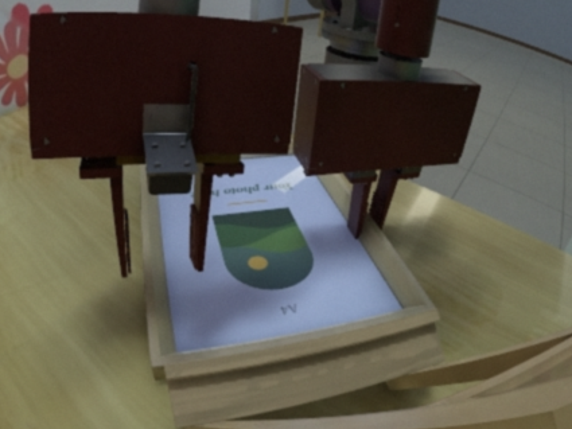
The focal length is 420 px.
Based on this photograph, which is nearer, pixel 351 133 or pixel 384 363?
pixel 384 363

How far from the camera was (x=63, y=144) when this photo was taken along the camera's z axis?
0.210 m

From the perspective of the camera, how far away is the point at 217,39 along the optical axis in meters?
0.222

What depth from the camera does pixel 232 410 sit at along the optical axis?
0.722ft

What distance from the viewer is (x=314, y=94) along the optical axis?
1.002ft

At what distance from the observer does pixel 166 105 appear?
22.5 centimetres

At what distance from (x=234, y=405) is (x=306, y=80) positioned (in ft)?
0.790

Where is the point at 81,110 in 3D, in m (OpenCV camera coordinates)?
(-0.113, -0.057, 0.207)

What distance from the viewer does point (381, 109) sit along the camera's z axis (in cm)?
32.2

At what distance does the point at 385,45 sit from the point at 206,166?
17.2cm

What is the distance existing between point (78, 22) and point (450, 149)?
327mm

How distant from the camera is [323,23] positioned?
573 mm

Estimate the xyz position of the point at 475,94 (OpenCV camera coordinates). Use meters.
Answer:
(0.173, -0.107, 0.341)

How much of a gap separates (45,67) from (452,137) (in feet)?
1.099

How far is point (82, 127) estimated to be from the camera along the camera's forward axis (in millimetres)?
211

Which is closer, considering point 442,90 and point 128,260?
point 128,260

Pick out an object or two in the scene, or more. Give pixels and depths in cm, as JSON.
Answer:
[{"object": "light wooden easel stand", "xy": [547, 426], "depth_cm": 3.6}]

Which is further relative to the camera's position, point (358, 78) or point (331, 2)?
point (331, 2)
